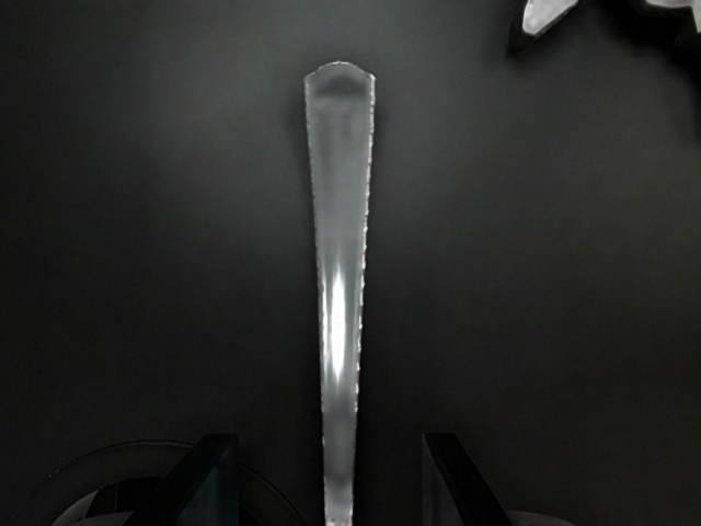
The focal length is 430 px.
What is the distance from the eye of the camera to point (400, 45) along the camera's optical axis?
0.107m

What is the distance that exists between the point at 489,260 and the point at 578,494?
61 mm

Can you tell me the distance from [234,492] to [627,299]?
0.328 feet

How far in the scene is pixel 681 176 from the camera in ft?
0.346

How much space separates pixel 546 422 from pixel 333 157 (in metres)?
0.082

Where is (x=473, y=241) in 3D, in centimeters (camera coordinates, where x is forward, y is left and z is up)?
(10.6, -3.0, 0.5)

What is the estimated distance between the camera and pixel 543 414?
0.105 metres

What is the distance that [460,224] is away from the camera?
106 mm

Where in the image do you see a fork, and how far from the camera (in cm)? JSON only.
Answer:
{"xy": [335, 215], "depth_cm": 10.3}

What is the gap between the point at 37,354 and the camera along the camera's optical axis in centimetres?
10.8

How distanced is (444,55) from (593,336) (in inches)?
3.06

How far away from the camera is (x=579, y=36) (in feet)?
0.349

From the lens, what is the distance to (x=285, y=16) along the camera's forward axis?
10.8 centimetres

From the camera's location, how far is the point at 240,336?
0.107 m

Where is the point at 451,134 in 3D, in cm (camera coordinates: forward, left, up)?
(10.7, -2.5, 3.2)
